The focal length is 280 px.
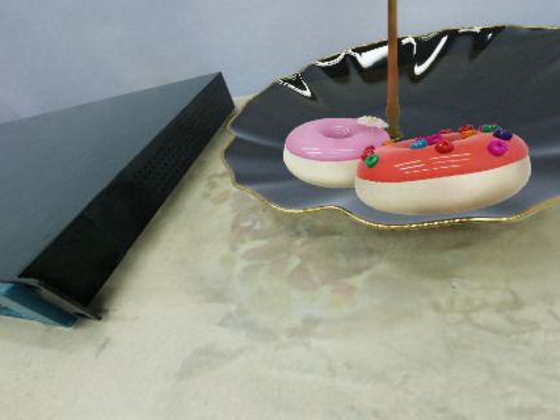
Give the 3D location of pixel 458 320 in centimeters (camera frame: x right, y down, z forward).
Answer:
(7.3, 4.6, 11.5)

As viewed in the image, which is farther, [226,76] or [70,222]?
[226,76]

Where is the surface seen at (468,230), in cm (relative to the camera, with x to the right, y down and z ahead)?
(9.7, 1.0, 14.4)

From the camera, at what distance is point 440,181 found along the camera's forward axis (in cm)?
10.2

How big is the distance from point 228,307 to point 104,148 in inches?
7.56

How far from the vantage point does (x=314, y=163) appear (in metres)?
0.162

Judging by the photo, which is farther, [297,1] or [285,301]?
[297,1]

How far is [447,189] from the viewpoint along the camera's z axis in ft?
0.332

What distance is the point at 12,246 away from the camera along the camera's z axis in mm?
168

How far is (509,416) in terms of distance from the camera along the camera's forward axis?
0.091m

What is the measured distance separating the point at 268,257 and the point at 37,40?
535 mm

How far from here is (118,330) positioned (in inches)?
6.28

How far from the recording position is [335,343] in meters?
0.122

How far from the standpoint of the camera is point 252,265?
16.7cm

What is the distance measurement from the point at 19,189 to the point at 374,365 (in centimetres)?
29.1

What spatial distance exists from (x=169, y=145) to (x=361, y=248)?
0.189 metres

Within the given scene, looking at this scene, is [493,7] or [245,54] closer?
[493,7]
